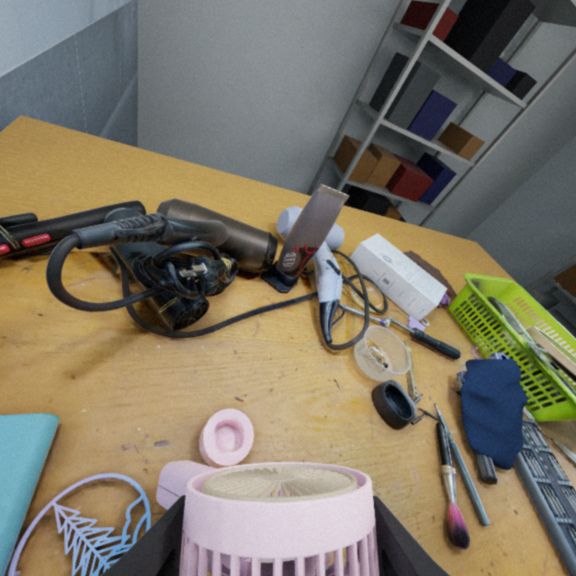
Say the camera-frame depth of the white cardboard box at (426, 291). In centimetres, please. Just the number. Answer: 44.7
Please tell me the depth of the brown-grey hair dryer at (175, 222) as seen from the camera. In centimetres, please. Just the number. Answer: 21.1
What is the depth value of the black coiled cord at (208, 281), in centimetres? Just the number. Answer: 22.4
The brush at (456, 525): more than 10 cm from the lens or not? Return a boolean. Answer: true
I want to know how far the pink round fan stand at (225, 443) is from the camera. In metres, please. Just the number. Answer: 0.227
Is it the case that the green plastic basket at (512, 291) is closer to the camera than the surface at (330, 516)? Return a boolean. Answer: false
